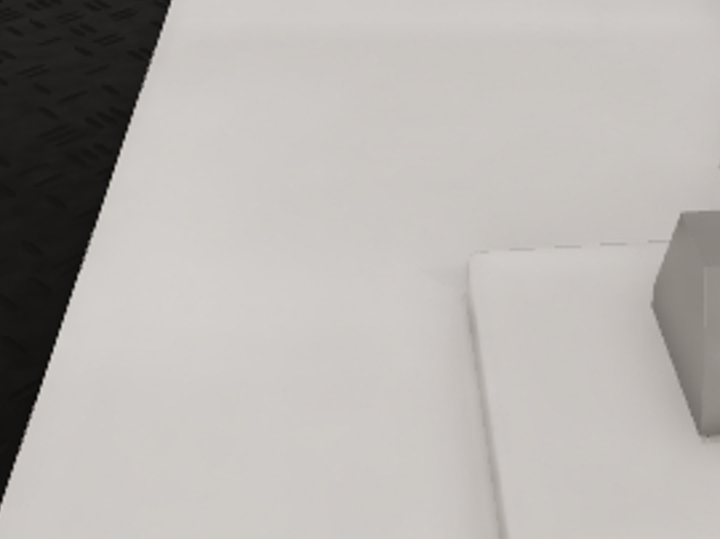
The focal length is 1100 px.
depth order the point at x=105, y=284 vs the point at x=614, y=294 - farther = the point at x=105, y=284
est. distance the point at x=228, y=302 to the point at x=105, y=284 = 17 millimetres
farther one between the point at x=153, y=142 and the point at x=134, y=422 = the point at x=153, y=142
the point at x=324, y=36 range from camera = 209 millimetres
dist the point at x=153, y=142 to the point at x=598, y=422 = 93 millimetres
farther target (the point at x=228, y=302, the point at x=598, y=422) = the point at x=228, y=302
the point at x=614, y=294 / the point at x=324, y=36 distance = 98 millimetres
